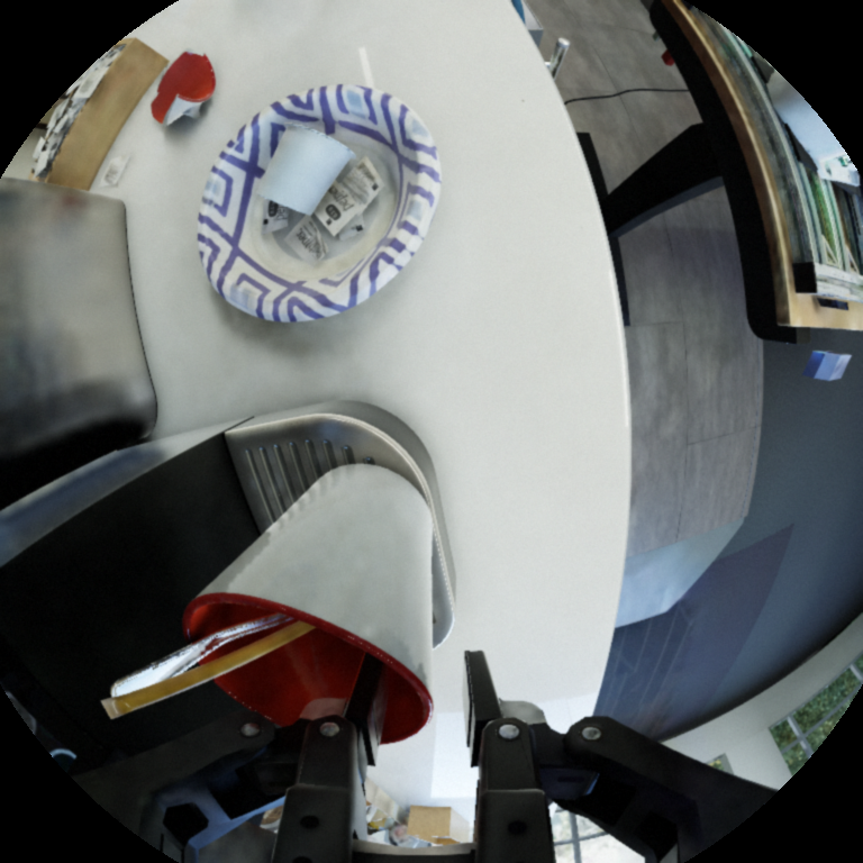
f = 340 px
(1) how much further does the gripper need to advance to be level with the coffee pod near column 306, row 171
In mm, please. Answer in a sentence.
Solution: Along where the gripper points, the separation between its tips and the coffee pod near column 306, row 171 is 27 mm.
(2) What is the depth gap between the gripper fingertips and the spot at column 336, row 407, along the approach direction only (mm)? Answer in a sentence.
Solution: Only counting the approach direction, the spot at column 336, row 407 is forward of the fingertip plane by 87 mm.
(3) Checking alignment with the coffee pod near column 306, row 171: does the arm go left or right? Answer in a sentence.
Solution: The side of the gripper that the coffee pod near column 306, row 171 is on is the left.
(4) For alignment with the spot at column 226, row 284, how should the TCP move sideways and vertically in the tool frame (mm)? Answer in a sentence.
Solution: The alignment correction needed for the spot at column 226, row 284 in the gripper's frame is 115 mm left and 171 mm up.
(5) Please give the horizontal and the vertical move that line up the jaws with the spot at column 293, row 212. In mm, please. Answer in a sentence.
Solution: Getting the TCP in line with the spot at column 293, row 212 takes 86 mm left and 230 mm up.
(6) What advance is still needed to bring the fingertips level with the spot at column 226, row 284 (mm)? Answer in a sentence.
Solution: In the pointing direction, the distance still to close between the jaws and the spot at column 226, row 284 is 51 mm.
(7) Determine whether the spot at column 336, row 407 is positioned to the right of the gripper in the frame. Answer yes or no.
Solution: no
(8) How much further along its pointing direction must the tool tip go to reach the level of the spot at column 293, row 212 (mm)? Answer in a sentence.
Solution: Projected onto the approach axis, the distance from the fingertips to the spot at column 293, row 212 comes to 67 mm.
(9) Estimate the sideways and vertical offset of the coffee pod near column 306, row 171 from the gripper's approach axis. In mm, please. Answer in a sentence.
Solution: In the tool frame, pointing the fingers straight at the coffee pod near column 306, row 171 calls for a shift of 64 mm left and 225 mm up.
